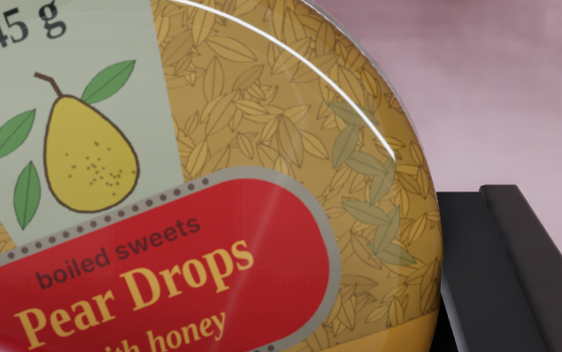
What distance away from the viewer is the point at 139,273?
0.355 feet

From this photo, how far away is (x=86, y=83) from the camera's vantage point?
0.105 meters

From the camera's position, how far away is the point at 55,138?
0.347ft

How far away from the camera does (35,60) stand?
0.104m

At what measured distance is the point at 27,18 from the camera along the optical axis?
0.341 ft

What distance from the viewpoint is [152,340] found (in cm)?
11.0

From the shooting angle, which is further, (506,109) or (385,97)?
(506,109)

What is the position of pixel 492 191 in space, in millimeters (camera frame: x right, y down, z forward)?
(25, 2, 123)

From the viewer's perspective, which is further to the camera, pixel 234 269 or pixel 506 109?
pixel 506 109

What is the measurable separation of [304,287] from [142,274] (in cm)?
1.7

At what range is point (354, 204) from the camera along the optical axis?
108 mm

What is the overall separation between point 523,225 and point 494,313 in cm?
1.6

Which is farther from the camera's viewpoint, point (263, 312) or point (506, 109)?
point (506, 109)

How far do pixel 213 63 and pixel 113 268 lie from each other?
0.024 metres

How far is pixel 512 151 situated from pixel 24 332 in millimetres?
101

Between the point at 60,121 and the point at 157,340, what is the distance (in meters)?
0.026

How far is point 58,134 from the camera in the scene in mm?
106

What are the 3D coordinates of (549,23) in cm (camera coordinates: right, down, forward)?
(4.6, -2.6, 17.5)

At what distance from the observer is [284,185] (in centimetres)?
10.8

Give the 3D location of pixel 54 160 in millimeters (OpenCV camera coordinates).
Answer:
(-24, -2, 106)
